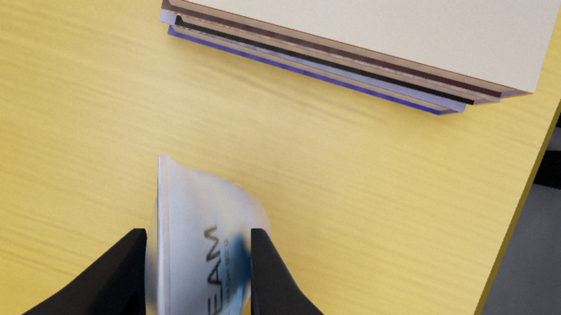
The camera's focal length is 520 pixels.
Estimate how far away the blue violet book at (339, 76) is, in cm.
28.6
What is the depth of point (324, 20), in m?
0.208
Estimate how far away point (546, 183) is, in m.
0.742
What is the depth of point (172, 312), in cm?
8.0
